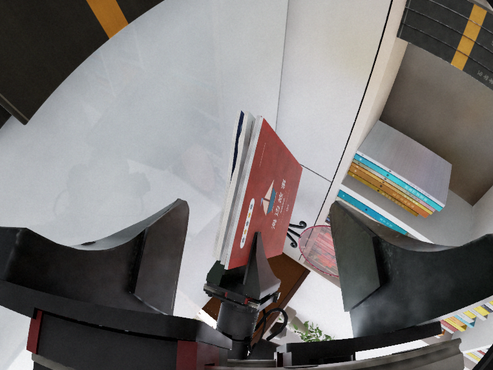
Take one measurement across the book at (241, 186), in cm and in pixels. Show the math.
True size ≈ 16.5 cm
Opposite edges: (222, 264), (259, 115)
Apparent size = √((259 - 222)² + (264 - 115)²) = 154 px
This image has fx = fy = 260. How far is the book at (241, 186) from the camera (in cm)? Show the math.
Distance from the camera = focal length × true size / apparent size = 260 × 16.5 / 154 = 27.9 cm
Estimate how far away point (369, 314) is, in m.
0.10
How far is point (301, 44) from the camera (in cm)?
39.1
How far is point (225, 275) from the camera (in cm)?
32.5
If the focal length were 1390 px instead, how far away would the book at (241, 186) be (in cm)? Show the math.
Distance from the camera = focal length × true size / apparent size = 1390 × 16.5 / 154 = 148.9 cm
